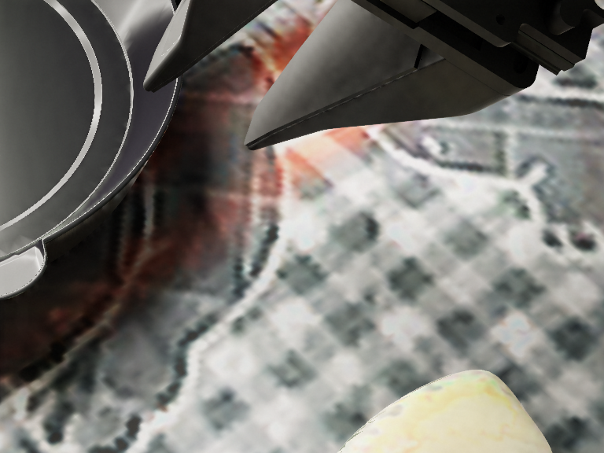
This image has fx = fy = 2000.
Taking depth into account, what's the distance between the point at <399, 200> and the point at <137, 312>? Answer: It comes to 77 mm.
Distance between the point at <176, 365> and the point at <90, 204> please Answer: 45 mm
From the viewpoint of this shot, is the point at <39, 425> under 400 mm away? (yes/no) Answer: no
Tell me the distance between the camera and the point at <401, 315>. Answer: It's 498 mm away.
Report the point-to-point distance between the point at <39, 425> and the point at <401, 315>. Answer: ~94 mm
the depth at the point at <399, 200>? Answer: About 521 mm from the camera.
